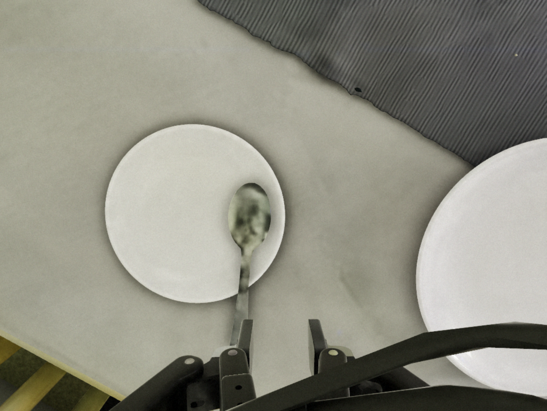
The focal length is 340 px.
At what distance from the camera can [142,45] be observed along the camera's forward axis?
0.258 m

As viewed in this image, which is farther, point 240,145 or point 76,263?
point 76,263

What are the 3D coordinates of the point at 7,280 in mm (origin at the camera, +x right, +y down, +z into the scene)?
(-222, 62, 281)

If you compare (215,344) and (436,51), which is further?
(215,344)

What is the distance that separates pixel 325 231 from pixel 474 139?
13.4 centimetres

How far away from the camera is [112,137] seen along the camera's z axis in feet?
0.874

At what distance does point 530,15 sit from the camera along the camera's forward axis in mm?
248

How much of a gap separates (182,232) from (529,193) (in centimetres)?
26.8

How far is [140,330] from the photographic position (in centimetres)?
28.4

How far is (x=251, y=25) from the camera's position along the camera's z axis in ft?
0.827

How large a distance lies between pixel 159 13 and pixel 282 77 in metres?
0.104

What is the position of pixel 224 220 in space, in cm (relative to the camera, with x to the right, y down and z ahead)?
(-3.9, 1.2, 26.7)

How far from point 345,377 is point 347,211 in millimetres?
212

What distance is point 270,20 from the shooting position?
252 mm

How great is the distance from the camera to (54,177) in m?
0.271

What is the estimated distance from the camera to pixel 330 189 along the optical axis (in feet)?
0.879

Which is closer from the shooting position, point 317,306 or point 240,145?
point 240,145

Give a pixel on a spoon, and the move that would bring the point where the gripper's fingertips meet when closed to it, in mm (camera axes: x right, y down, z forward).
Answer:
(254,206), offset (-19, -77, 61)
